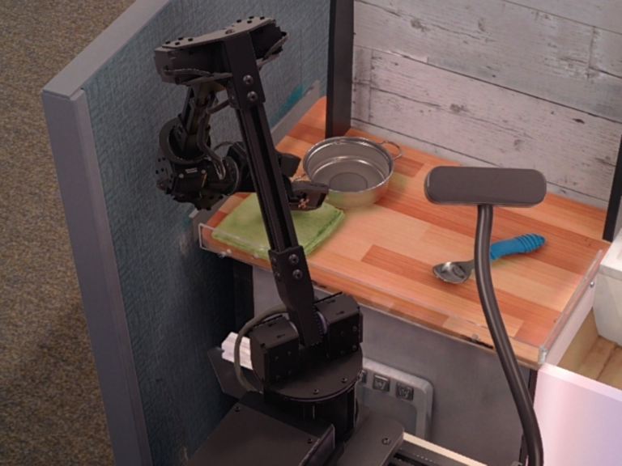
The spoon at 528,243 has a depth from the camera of 1.68m.
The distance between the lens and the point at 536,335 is 1.60m.
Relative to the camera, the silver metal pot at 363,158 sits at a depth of 1.80m.
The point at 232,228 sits 1.70m from the camera.
